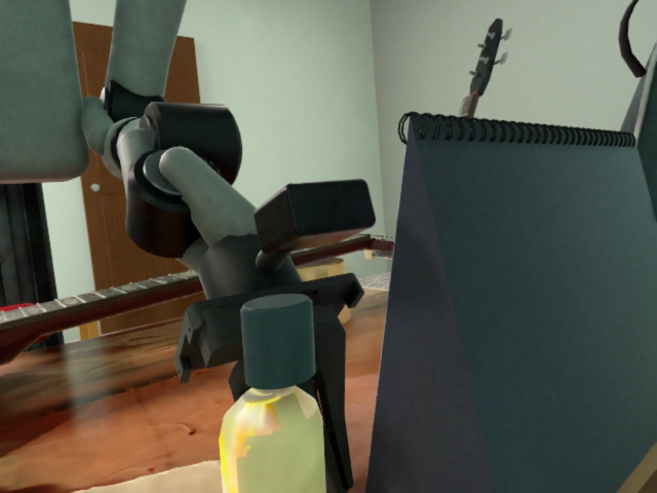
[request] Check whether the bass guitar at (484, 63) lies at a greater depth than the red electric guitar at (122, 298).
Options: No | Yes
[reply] Yes
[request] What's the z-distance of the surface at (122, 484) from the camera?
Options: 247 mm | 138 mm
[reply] 247 mm
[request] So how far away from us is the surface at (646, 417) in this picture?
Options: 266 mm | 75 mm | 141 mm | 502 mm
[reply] 266 mm
